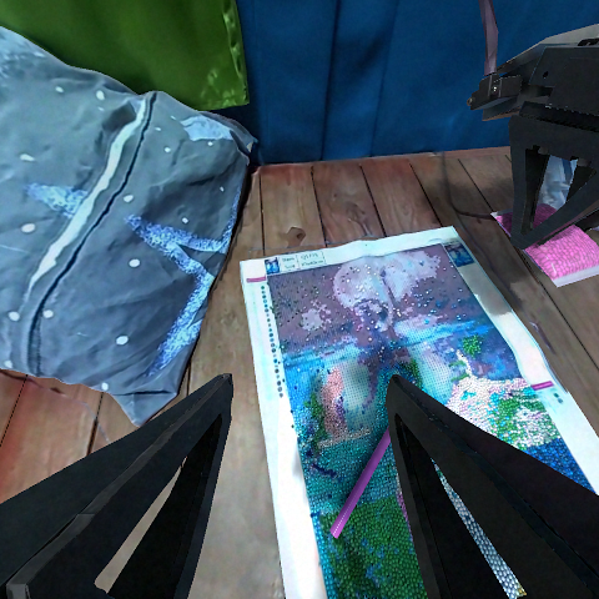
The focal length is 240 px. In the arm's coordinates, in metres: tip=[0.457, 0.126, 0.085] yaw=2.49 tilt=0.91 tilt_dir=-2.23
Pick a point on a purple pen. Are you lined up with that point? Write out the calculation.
Purple pen: pixel (379, 453)
Spot straight below the gripper: (308, 404)
Error right in the picture ≈ 0.061 m
Error up in the picture ≈ -0.038 m
Picture right, in the arm's axes = (cos(yaw), sin(yaw)) = (cos(2.49), sin(2.49)) = (-0.795, 0.606)
Picture up, in the arm's axes = (-sin(yaw), cos(yaw)) = (-0.606, -0.795)
Move = error right · picture right + error up · picture up = 0.061 · (-0.795, 0.606) + (-0.038) · (-0.606, -0.795) = (-0.025, 0.067) m
Target = tip + move = (0.457, 0.126) + (-0.025, 0.067) = (0.432, 0.193) m
Length of the move = √((-0.025)² + 0.067²) = 0.072 m
Lined up (within 0.02 m)? 0.072 ≥ 0.02, so no
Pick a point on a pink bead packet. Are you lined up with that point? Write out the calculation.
Pink bead packet: pixel (575, 253)
Spot straight below the gripper: (308, 404)
Error right in the picture ≈ 0.178 m
Error up in the picture ≈ 0.088 m
Picture right, in the arm's axes = (cos(yaw), sin(yaw)) = (cos(2.49), sin(2.49)) = (-0.795, 0.606)
Picture up, in the arm's axes = (-sin(yaw), cos(yaw)) = (-0.606, -0.795)
Move = error right · picture right + error up · picture up = 0.178 · (-0.795, 0.606) + 0.088 · (-0.606, -0.795) = (-0.195, 0.038) m
Target = tip + move = (0.457, 0.126) + (-0.195, 0.038) = (0.262, 0.164) m
Length of the move = √((-0.195)² + 0.038²) = 0.199 m
Lined up (within 0.02 m)? 0.199 ≥ 0.02, so no
